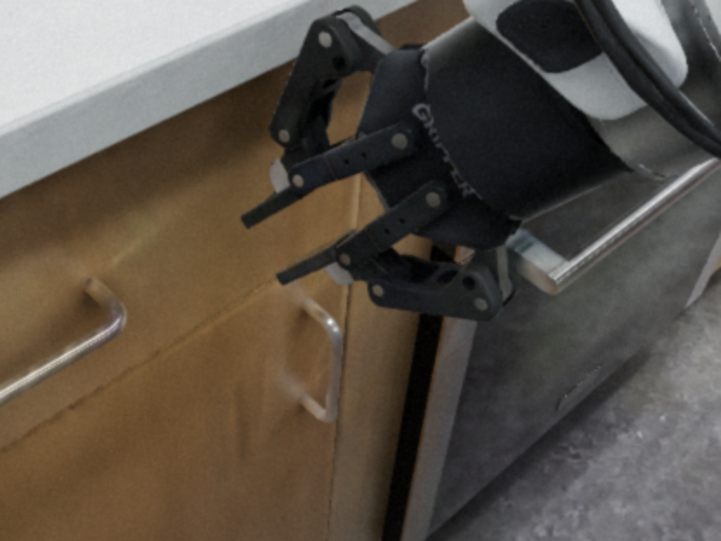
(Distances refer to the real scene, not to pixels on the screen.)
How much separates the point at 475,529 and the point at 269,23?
3.077 feet

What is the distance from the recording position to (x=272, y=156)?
0.511 meters

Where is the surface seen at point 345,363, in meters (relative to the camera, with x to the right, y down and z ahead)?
(-0.011, 0.068, 0.723)

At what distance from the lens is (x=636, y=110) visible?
0.953ft

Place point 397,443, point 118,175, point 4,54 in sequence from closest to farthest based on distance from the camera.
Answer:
1. point 4,54
2. point 118,175
3. point 397,443

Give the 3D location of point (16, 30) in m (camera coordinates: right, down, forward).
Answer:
(-0.138, -0.096, 0.407)

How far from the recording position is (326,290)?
0.635 m

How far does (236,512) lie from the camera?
0.731 m

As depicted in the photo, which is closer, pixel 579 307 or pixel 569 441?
pixel 579 307

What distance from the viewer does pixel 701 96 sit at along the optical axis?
283 millimetres

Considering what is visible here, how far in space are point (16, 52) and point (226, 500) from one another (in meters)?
0.400

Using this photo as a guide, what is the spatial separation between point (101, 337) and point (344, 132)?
0.181 metres

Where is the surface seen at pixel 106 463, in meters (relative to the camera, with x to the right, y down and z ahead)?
(-0.146, 0.111, 0.569)

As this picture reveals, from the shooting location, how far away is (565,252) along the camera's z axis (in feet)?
2.768

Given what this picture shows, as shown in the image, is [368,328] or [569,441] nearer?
[368,328]

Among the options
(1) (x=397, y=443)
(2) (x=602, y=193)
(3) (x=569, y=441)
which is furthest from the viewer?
(3) (x=569, y=441)

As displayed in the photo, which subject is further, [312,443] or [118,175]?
[312,443]

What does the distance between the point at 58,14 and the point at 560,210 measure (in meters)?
0.463

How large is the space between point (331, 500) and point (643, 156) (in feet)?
2.024

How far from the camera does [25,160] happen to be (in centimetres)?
38.0

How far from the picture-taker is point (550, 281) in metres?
0.742

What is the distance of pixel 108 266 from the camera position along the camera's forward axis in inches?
18.47

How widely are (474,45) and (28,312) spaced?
240 mm
